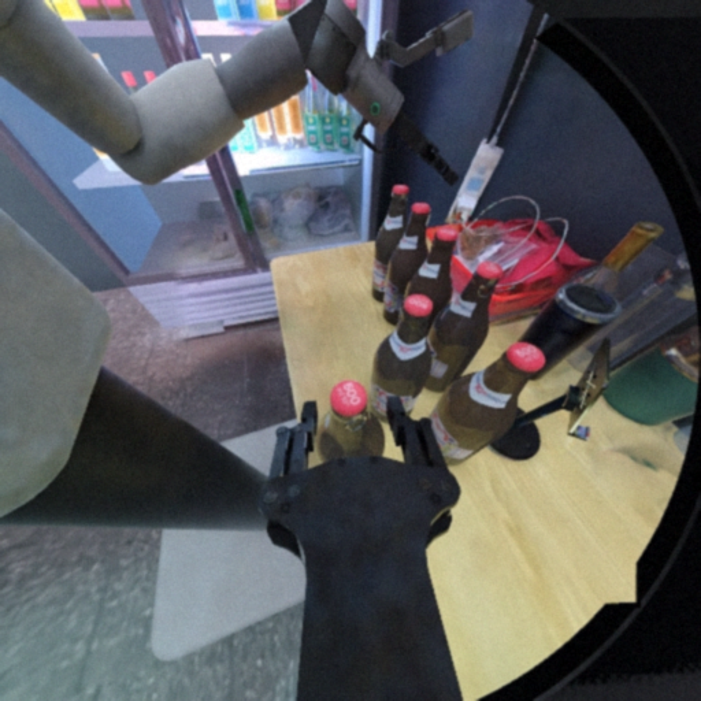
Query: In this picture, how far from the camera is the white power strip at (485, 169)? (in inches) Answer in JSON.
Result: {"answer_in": 21.7}
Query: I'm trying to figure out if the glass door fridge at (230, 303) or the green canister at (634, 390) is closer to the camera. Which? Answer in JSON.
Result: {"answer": "green canister"}
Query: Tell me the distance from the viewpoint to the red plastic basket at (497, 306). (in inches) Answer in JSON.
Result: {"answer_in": 19.3}
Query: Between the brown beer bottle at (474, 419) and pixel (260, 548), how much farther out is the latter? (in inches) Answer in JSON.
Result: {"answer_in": 16.4}
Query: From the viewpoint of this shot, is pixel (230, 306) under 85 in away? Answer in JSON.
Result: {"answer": true}
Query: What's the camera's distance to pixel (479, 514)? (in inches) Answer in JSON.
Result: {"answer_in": 12.8}
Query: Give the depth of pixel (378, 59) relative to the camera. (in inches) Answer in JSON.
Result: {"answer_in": 13.8}
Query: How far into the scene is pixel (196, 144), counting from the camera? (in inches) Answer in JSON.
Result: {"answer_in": 13.8}
